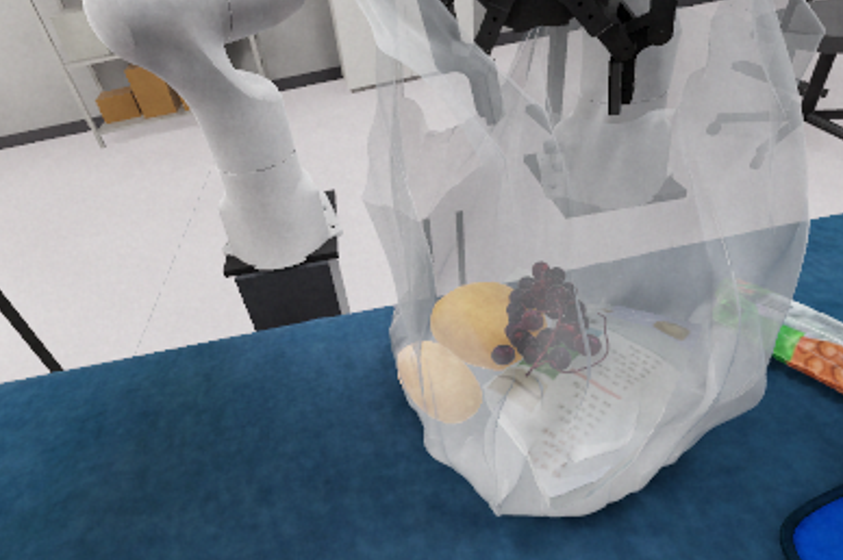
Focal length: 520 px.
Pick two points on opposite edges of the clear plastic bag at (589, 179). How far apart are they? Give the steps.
Real size ~ 23.5 cm
Edge pixels: (371, 223), (805, 136)
Apparent size = sqrt((805 - 371)**2 + (223 - 136)**2) = 443 px
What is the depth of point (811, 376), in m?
0.471
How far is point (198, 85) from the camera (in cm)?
58.5
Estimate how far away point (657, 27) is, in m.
0.276
